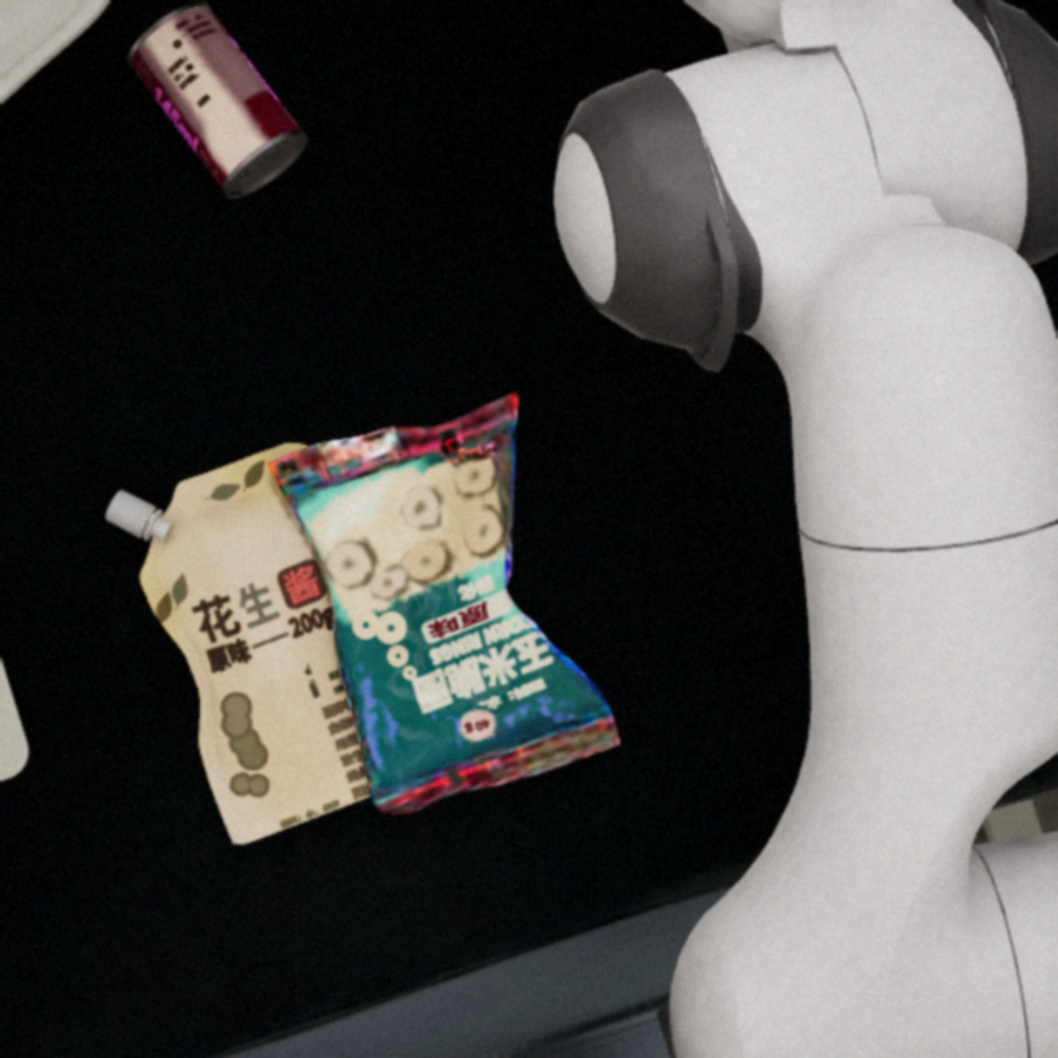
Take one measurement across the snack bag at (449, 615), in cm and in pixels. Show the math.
Physical size ≈ 19.0 cm
Edge pixels: (393, 426), (500, 783)
Size in the image = √((500 − 393)² + (783 − 426)²) = 373 px
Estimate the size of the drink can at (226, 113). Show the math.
Physical size ≈ 10.2 cm
Edge pixels: (158, 20), (275, 178)
Size in the image = √((275 − 158)² + (178 − 20)²) = 197 px
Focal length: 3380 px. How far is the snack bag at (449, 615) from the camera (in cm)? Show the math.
Depth = focal length × physical size ÷ size in the image = 3380 × 19.0 ÷ 373 = 172.2 cm
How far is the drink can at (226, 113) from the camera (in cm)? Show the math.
Depth = focal length × physical size ÷ size in the image = 3380 × 10.2 ÷ 197 = 175.0 cm
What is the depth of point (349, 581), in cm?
166.9
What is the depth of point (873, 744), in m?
1.270
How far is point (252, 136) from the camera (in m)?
1.706
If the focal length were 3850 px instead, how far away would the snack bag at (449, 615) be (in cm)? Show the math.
Depth = focal length × physical size ÷ size in the image = 3850 × 19.0 ÷ 373 = 196.1 cm
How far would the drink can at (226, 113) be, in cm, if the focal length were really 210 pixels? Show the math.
Depth = focal length × physical size ÷ size in the image = 210 × 10.2 ÷ 197 = 10.9 cm
